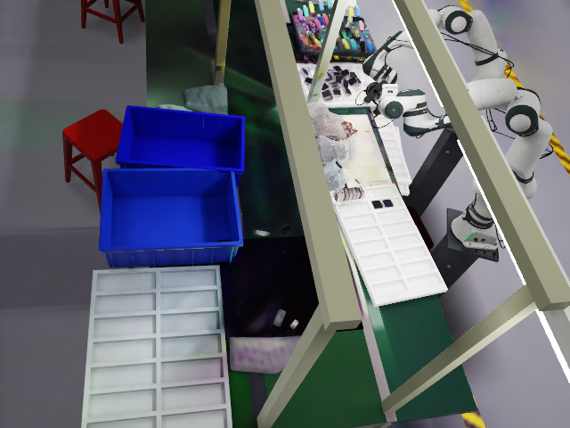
- the depth at the blue crate at <148, 137>, in m?
- Approx. 2.32 meters
- How far would I have to move to get from the surface at <487, 95> to the blue crate at <148, 137> in a straight line, in m?
- Approx. 1.45 meters
- How far is it from the white compartment tray at <406, 259> over to the upright post at <328, 47>, in m?
- Approx. 1.00 meters
- What's the straight distance from the surface at <191, 102> over to the surface at <251, 201>, in m?
- Approx. 0.64 meters
- How much distance lies between the surface at <492, 249> and the surface at <104, 372>, point to point, in m?
- Approx. 1.68 meters
